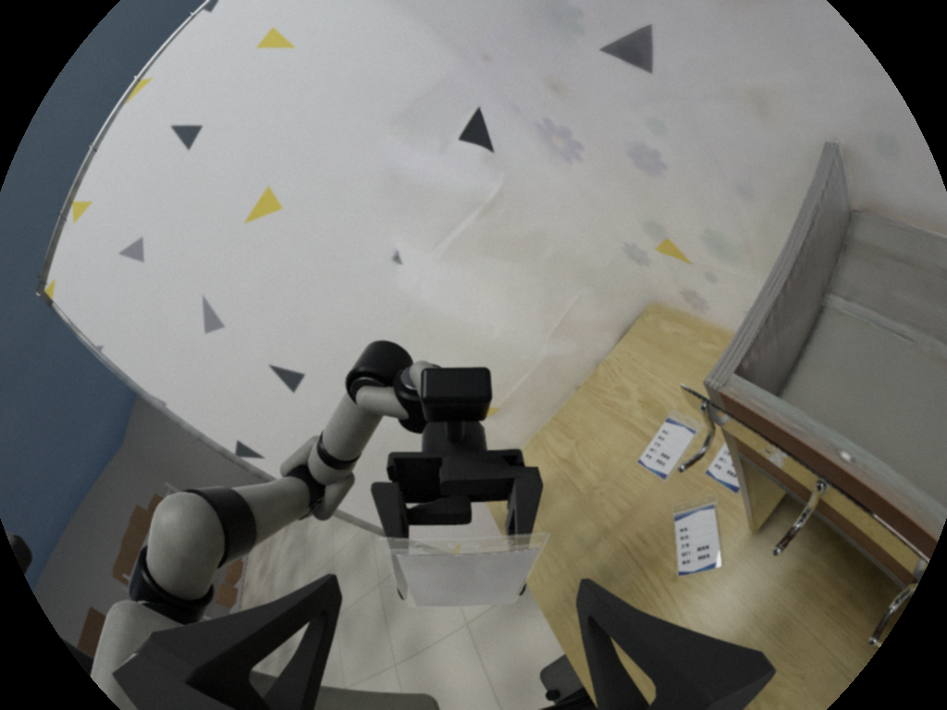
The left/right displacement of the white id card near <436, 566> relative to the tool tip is 12 millimeters to the left.
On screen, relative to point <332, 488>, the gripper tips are lower.
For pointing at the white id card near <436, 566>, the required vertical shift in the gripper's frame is down.
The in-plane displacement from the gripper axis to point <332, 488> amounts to 205 millimeters to the left and 150 millimeters down.
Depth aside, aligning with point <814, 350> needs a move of 237 millimeters to the right and 84 millimeters up.
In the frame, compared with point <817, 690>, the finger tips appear higher.
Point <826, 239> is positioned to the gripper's right.
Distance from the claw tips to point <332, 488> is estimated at 426 millimeters.
